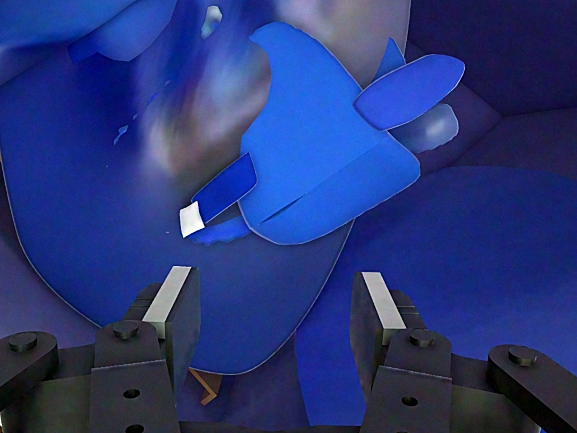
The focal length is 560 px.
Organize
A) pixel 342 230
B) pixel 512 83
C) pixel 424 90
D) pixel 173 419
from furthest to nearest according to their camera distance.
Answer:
pixel 512 83
pixel 342 230
pixel 424 90
pixel 173 419

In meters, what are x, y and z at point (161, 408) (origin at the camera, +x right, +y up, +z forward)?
(-0.019, -0.028, 0.082)

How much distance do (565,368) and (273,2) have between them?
40.0cm

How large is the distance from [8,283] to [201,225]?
20.7 centimetres

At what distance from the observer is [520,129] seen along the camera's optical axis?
934 mm

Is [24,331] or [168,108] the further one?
[168,108]

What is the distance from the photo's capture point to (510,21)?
29.68 inches

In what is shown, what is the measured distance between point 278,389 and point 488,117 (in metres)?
0.666

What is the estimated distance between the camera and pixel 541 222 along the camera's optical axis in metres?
0.618

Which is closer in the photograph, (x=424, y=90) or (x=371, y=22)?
(x=424, y=90)

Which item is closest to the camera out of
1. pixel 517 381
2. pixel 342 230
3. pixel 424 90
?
pixel 517 381

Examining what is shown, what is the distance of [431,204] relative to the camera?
818 mm

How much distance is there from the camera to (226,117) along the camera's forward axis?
1.779ft

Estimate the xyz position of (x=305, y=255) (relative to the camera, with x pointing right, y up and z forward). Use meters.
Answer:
(0.018, -0.042, 0.602)

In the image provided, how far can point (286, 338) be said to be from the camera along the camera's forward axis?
62.9cm

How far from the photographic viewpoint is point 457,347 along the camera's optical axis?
17.15 inches

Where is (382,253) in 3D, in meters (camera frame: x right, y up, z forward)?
(0.117, -0.047, 0.706)

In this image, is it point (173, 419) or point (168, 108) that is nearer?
point (173, 419)

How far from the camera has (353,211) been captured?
566 millimetres

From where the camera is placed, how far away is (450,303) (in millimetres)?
525

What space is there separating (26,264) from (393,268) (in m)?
0.416

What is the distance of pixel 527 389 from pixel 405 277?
0.529 m

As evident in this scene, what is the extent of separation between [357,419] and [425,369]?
1.066ft
